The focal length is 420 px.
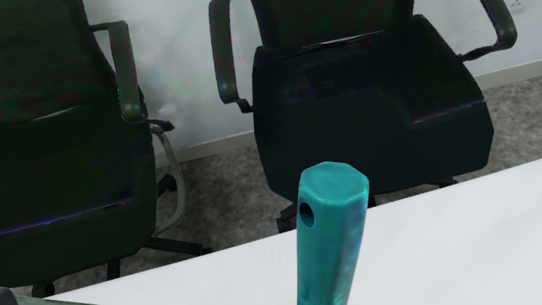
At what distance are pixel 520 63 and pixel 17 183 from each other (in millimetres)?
1668

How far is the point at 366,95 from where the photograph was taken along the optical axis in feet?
3.394

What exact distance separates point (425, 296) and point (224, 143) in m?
1.175

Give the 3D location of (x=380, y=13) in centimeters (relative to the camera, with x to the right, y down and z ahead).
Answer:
(28.8, -36.3, 109.4)

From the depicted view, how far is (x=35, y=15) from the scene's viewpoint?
94.1 centimetres

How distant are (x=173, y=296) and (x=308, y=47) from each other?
86.5 centimetres

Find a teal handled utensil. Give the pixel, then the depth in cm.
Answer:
(328, 267), 14.5 cm

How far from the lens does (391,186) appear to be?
2.859 feet

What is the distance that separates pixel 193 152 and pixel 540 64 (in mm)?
1324

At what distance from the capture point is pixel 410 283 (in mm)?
481

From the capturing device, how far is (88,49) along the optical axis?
1007 mm

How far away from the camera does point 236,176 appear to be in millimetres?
1524

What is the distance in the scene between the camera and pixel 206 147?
1575 mm

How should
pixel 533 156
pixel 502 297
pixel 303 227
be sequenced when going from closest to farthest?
pixel 303 227
pixel 502 297
pixel 533 156

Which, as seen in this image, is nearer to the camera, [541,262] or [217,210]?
[541,262]

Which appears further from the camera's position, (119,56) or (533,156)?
(533,156)

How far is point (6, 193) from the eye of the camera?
1032 millimetres

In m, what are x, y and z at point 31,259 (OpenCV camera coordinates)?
(-0.517, 0.231, 0.901)
